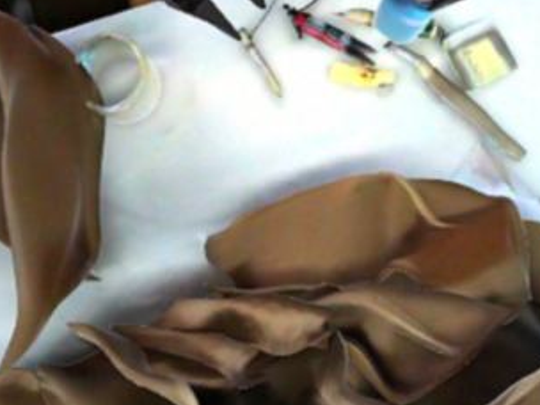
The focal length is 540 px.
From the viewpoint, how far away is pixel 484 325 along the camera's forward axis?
518mm

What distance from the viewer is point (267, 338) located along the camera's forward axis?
506mm

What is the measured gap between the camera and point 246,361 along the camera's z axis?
1.603 ft

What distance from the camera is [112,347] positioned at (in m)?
0.526

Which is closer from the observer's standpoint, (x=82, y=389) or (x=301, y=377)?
(x=301, y=377)

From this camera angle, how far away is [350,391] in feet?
1.625

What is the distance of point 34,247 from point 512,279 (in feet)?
1.523

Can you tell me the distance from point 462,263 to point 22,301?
1.395 feet

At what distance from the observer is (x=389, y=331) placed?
1.705 feet

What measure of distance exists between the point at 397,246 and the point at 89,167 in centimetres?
35.3

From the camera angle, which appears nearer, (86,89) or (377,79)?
(86,89)

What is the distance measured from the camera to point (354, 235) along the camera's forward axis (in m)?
0.589

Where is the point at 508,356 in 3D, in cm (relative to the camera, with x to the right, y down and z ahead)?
(21.3, 14.1, 53.0)

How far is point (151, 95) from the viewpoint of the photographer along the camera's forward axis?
0.651 metres

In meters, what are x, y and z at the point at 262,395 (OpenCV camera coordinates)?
(-0.009, 0.182, 0.506)

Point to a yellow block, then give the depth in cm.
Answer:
(356, 71), 67.1 cm

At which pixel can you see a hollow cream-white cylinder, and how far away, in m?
(107, 43), 0.625 m

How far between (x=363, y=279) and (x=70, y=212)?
0.315 meters

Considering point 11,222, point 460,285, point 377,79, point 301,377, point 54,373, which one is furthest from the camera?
point 377,79

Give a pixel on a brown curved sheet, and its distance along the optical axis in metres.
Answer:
(22, 135), 0.503 metres
